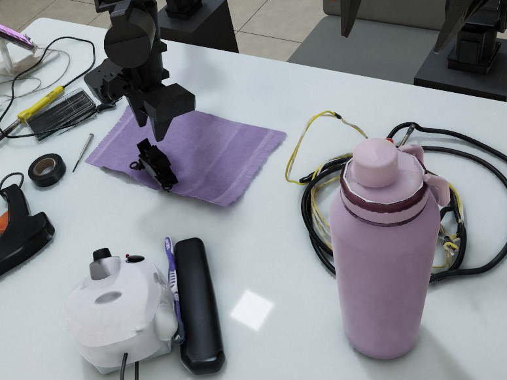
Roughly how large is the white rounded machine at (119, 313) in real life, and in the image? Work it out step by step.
Actual span ≈ 14.5 cm
Endpoints: (98, 249), (136, 361)
Span in the image = √((136 - 98)² + (361 - 249)²) = 118 px
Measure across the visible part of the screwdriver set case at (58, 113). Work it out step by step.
Actual span ≈ 13.3 cm
Endpoints: (30, 130), (89, 96)
Span in the image = √((89 - 30)² + (130 - 96)²) = 68 px
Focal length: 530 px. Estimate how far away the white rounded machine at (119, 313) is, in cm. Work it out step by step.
Distance from the camera = focal length · actual span / span in the image = 530 · 14.5 / 118 = 65.1 cm
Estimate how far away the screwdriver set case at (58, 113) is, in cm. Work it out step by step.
Distance from the camera = focal length · actual span / span in the image = 530 · 13.3 / 68 = 103.7 cm
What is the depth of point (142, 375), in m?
0.65
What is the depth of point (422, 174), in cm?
41.8
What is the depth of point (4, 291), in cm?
79.5
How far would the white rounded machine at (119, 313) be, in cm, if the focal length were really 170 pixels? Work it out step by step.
Distance from the camera = focal length · actual span / span in the image = 170 · 14.5 / 118 = 20.9 cm
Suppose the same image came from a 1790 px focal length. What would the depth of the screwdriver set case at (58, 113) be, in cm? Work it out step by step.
Distance from the camera = focal length · actual span / span in the image = 1790 · 13.3 / 68 = 350.1 cm
